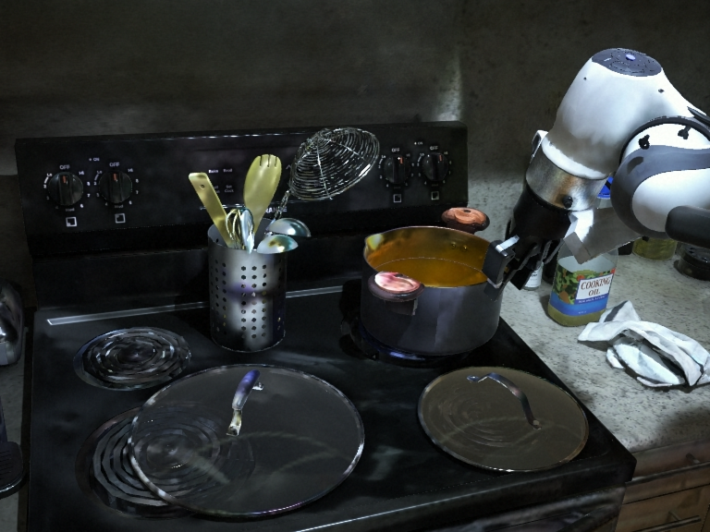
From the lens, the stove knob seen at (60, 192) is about 1.20 metres away.
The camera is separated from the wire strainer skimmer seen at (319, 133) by 1.21 metres.
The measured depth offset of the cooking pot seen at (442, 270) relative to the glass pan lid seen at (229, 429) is 0.42 metres.
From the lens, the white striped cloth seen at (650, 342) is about 1.29 metres away.
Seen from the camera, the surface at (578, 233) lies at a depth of 0.88 metres.
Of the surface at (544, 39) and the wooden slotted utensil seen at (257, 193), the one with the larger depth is the surface at (544, 39).
